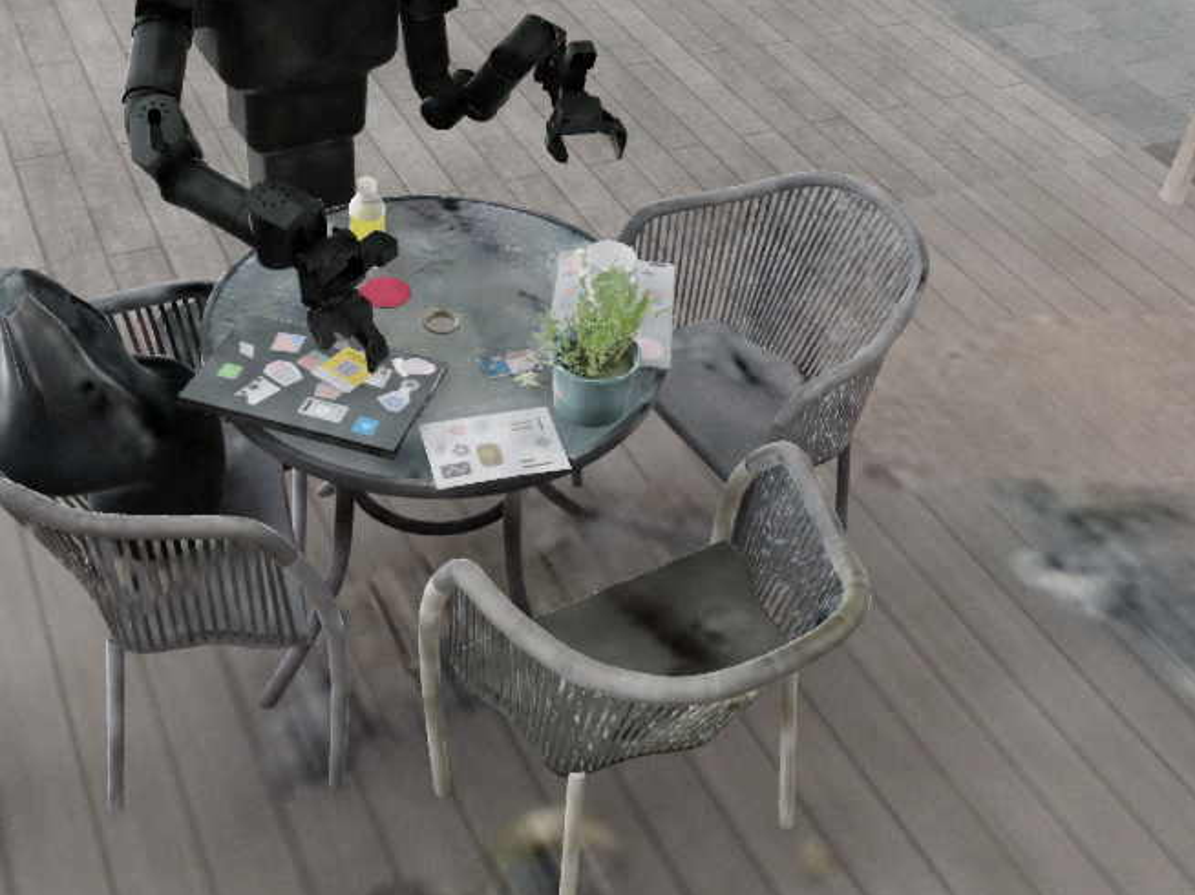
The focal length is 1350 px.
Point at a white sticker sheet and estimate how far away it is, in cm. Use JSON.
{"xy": [541, 448], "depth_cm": 211.2}
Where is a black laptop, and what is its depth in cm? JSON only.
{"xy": [240, 373], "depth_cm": 211.2}
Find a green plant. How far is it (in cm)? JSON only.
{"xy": [581, 388], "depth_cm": 210.5}
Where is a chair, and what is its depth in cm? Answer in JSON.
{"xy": [249, 598], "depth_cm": 205.7}
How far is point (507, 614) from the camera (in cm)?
188.0
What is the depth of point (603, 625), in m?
2.235
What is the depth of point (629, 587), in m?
2.307
